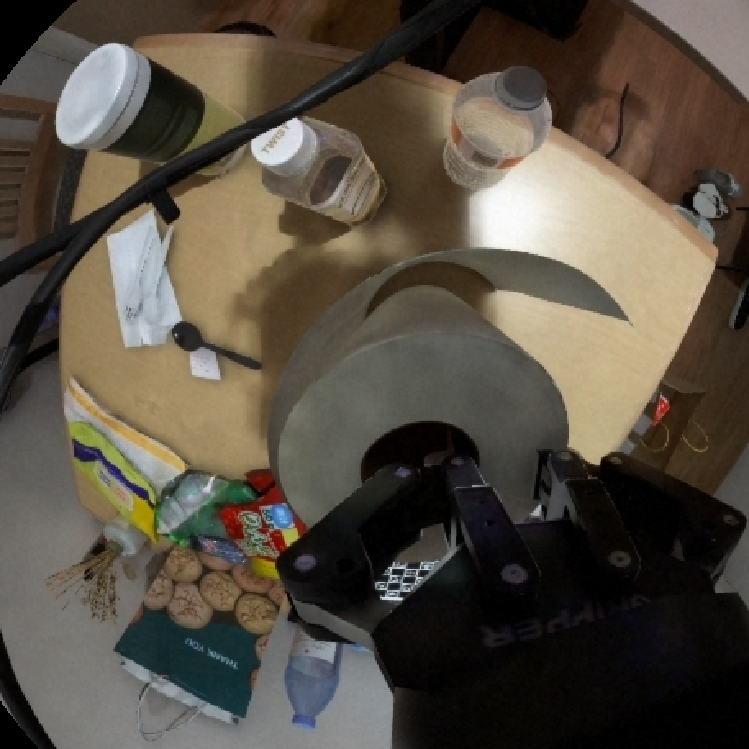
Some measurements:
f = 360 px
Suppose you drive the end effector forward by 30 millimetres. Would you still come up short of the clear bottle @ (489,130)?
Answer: Yes
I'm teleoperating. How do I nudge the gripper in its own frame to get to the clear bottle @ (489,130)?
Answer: 9 millimetres right, 167 millimetres up, 68 millimetres forward
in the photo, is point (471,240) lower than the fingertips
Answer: No
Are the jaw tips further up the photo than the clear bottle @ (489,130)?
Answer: No
